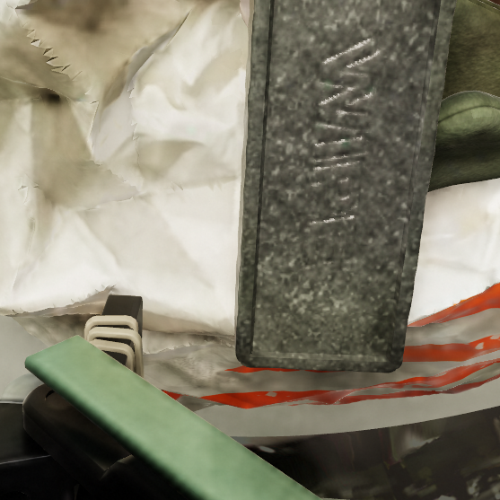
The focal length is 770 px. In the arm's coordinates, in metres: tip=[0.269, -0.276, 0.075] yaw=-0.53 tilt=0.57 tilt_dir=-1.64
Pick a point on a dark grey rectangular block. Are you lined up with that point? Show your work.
Dark grey rectangular block: pixel (338, 295)
Going straight down, the gripper lands at: (267, 160)
Error right in the picture ~ 0.017 m
Error up in the picture ~ -0.033 m
Picture right, in the arm's axes = (cos(yaw), sin(yaw)) = (cos(-0.53), sin(-0.53)) = (0.863, -0.506)
Picture up, in the arm's axes = (-sin(yaw), cos(yaw)) = (0.506, 0.863)
Move = error right * picture right + error up * picture up = 0.017 * (0.863, -0.506) + (-0.033) * (0.506, 0.863) = (-0.002, -0.037) m
Goal = tip + move = (0.269, -0.276) + (-0.002, -0.037) = (0.267, -0.313) m
Distance to move = sqrt((-0.002)**2 + (-0.037)**2) = 0.037 m
Lined up (within 0.02 m)? 0.037 >= 0.02, so no
